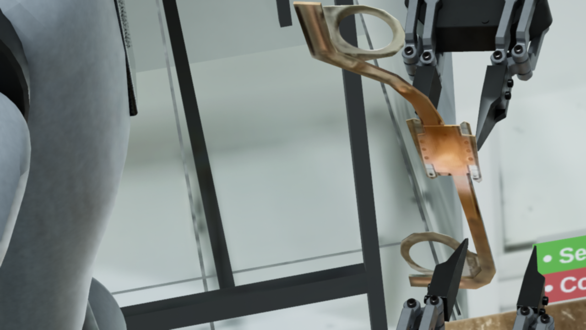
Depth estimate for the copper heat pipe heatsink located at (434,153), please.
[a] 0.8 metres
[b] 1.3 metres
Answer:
b
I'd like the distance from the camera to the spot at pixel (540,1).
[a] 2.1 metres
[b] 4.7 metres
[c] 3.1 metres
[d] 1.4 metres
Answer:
d
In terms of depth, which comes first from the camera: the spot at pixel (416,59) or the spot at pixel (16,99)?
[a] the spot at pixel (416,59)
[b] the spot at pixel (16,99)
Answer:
b
